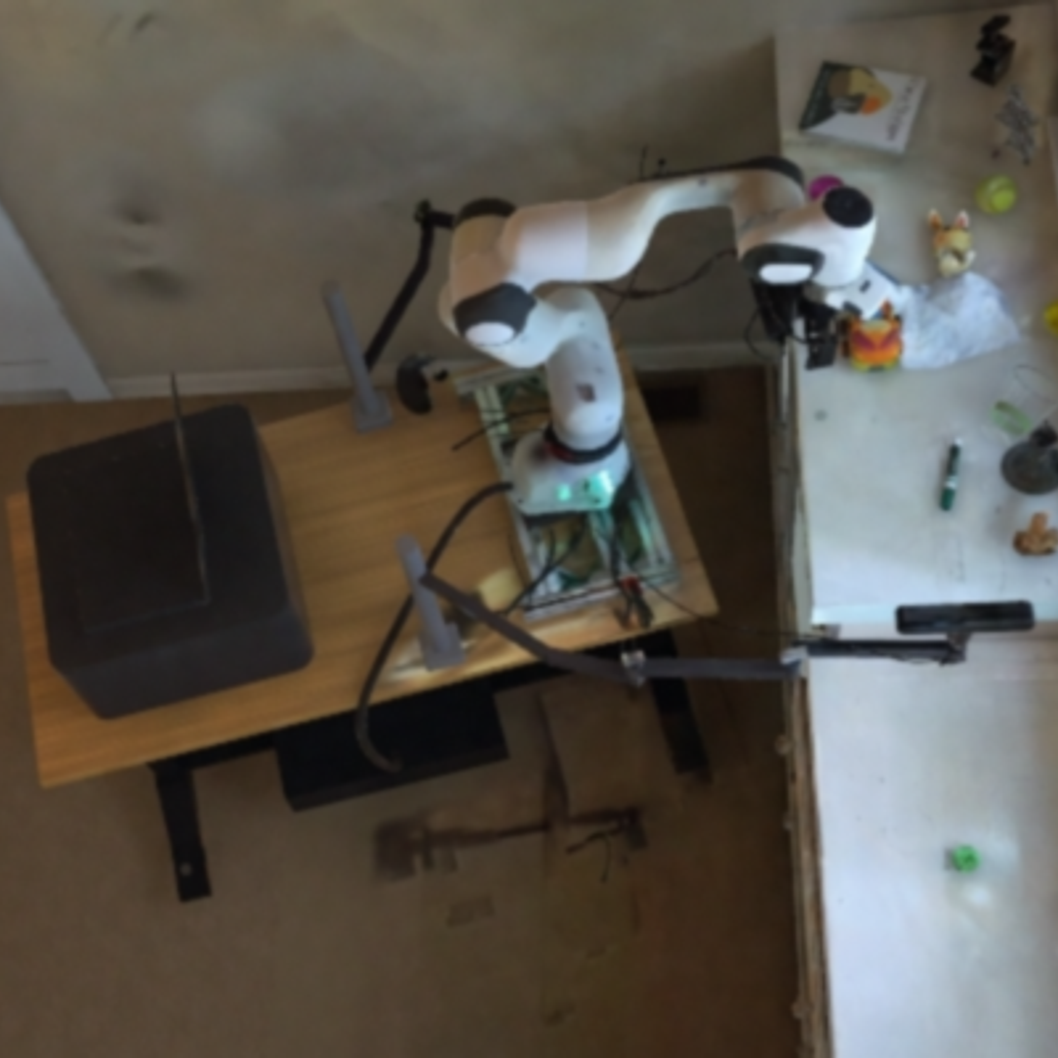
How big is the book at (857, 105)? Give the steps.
True size ≈ 18.3 cm
Edge pixels: (809, 96), (914, 116)
Apparent size = √((914 - 809)² + (116 - 96)²) = 107 px
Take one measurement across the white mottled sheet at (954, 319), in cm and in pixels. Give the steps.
True size ≈ 14.1 cm
Edge pixels: (947, 278), (961, 359)
Apparent size = √((961 - 947)² + (359 - 278)²) = 82 px
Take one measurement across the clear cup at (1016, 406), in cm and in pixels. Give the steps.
True size ≈ 12.5 cm
Edge pixels: (988, 436), (1048, 375)
Apparent size = √((1048 - 988)² + (436 - 375)²) = 86 px
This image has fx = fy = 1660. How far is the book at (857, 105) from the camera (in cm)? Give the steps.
Depth = focal length × true size / apparent size = 1660 × 18.3 / 107 = 283.9 cm
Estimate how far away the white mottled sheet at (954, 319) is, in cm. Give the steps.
Depth = focal length × true size / apparent size = 1660 × 14.1 / 82 = 285.4 cm
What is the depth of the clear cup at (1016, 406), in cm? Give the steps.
Depth = focal length × true size / apparent size = 1660 × 12.5 / 86 = 241.3 cm
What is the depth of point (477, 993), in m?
3.458
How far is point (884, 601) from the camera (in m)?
2.528
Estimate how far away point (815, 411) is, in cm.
269.7
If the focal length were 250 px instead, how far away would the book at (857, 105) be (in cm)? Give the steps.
Depth = focal length × true size / apparent size = 250 × 18.3 / 107 = 42.8 cm
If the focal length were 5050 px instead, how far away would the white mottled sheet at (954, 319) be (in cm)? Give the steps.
Depth = focal length × true size / apparent size = 5050 × 14.1 / 82 = 868.4 cm
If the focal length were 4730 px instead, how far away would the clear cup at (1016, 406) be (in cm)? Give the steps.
Depth = focal length × true size / apparent size = 4730 × 12.5 / 86 = 687.5 cm
